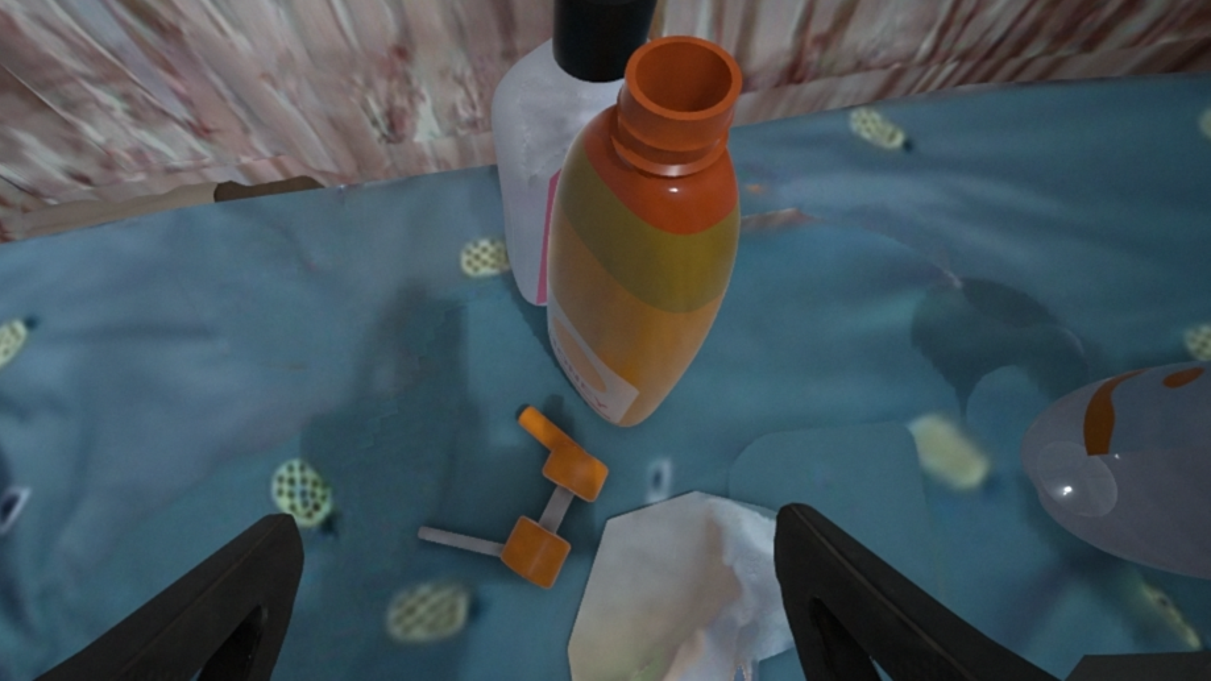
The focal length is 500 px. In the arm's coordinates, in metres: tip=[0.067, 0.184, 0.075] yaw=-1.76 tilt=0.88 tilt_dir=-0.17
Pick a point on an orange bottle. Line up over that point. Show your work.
Orange bottle: at (672, 215)
Spot straight below the gripper: (548, 521)
Gap right in the picture ≈ 0.033 m
Gap up in the picture ≈ 0.067 m
Picture right, in the arm's axes = (cos(yaw), sin(yaw)) = (cos(-1.76), sin(-1.76)) = (-0.188, -0.982)
Picture up, in the arm's axes = (-sin(yaw), cos(yaw)) = (0.982, -0.188)
Move = gap right · picture right + gap up · picture up = 0.033 · (-0.188, -0.982) + 0.067 · (0.982, -0.188) = (0.060, -0.045) m
Goal = tip + move = (0.067, 0.184) + (0.060, -0.045) = (0.127, 0.139) m
Distance to move = √(0.060² + (-0.045)²) = 0.075 m
Lined up to begin with (within 0.02 m)? 0.075 ≥ 0.02, so no
